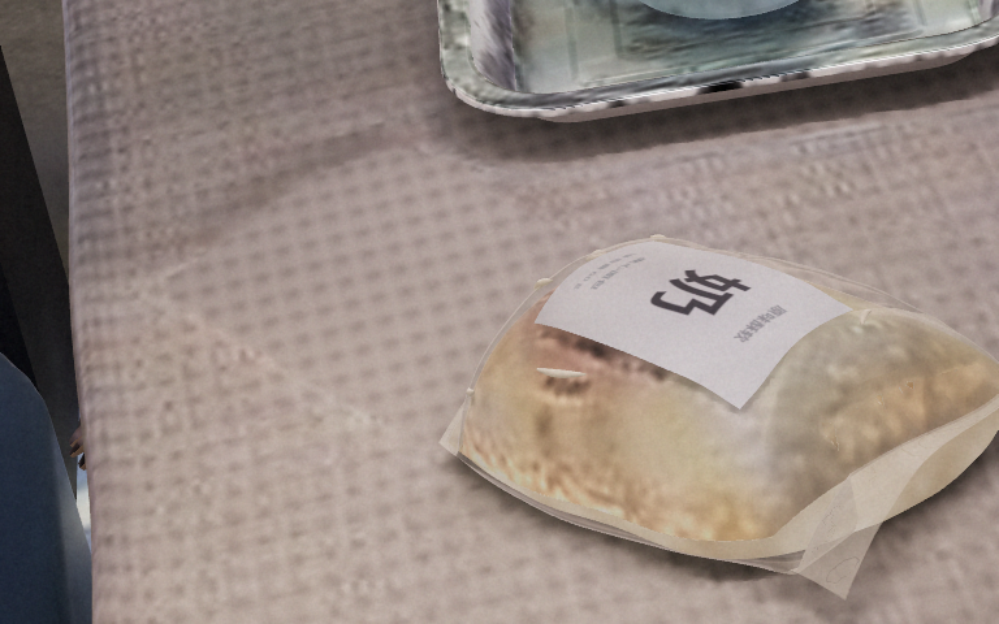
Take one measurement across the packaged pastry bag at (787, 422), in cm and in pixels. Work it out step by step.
Actual size: about 12.5 cm
Edges: (493, 340), (963, 471)
Apparent size = sqrt((963 - 493)^2 + (471 - 340)^2) = 488 px
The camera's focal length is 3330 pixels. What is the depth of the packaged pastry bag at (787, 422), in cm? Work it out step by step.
Distance = focal length * actual size / apparent size = 3330 * 12.5 / 488 = 85.3 cm
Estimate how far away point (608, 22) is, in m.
1.050
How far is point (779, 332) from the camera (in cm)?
82.8
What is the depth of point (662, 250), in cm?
87.1
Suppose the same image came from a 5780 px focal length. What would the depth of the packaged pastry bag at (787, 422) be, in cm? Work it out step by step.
Distance = focal length * actual size / apparent size = 5780 * 12.5 / 488 = 148.1 cm
